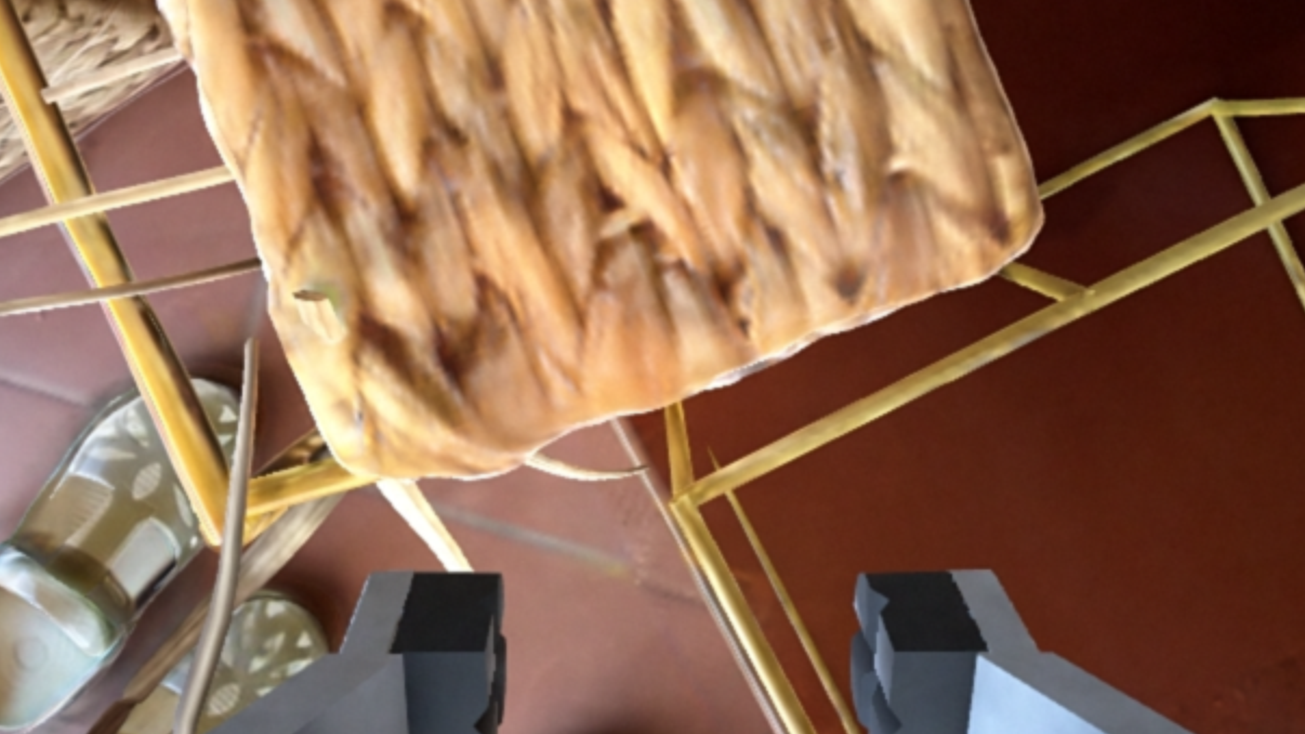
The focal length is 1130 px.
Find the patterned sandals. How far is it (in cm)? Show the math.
Pixel: (122, 518)
Edges: (12, 535), (133, 629)
Size in the image = √((133 − 12)² + (629 − 535)²) = 153 px
Actual size ≈ 8.5 cm
Depth = focal length × actual size / size in the image = 1130 × 8.5 / 153 = 62.8 cm
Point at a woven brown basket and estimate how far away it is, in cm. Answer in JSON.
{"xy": [665, 9], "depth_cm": 20.8}
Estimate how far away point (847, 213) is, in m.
0.210
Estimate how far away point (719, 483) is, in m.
0.314
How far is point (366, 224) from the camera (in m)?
0.215
